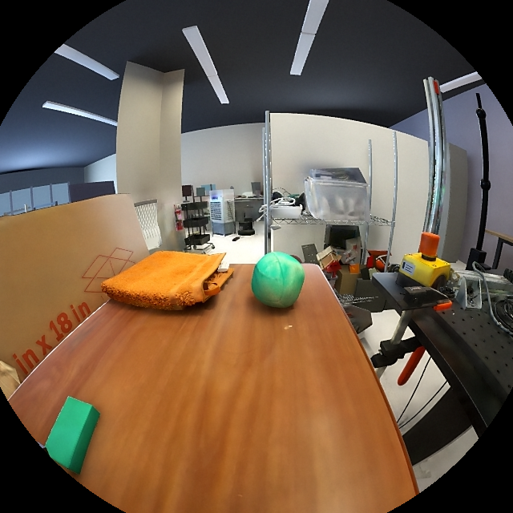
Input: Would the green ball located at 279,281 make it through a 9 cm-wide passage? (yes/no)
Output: Yes
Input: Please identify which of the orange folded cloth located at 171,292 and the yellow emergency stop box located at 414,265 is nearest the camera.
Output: orange folded cloth
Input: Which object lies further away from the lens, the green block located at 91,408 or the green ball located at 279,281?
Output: green ball
